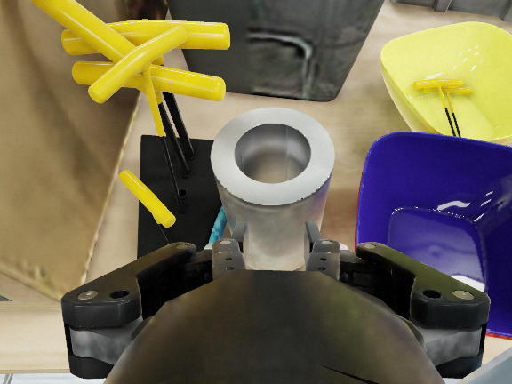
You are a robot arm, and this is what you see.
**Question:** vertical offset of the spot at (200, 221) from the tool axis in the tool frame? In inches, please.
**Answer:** down by 1.6 in

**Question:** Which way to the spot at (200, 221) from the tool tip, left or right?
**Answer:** left

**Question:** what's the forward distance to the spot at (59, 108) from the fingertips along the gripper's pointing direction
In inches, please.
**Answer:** about 5.9 in

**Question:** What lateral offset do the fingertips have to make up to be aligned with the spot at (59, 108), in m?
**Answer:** left by 0.210 m

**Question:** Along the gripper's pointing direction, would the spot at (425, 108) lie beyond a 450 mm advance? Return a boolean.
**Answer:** false

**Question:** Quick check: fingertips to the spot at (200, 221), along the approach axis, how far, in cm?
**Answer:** about 17.8 cm

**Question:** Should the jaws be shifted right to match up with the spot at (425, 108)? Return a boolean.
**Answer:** true

